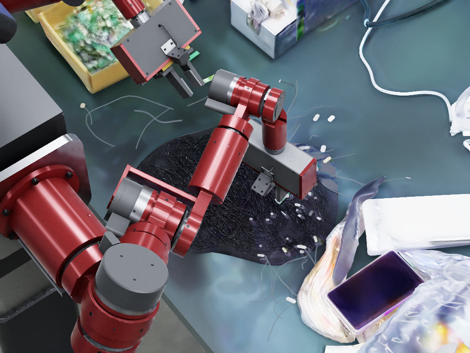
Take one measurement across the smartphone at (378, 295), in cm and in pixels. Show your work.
Physical size ≈ 9.7 cm
Opposite edges: (360, 269), (390, 312)
Size in the image = √((390 − 360)² + (312 − 269)²) = 52 px
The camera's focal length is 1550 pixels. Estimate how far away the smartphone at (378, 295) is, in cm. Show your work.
Depth = focal length × physical size / size in the image = 1550 × 9.7 / 52 = 289.1 cm
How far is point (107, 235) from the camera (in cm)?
221.5
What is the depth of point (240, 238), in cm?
282.9
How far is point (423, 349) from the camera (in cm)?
259.6
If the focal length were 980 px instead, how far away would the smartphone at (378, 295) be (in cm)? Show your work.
Depth = focal length × physical size / size in the image = 980 × 9.7 / 52 = 182.8 cm
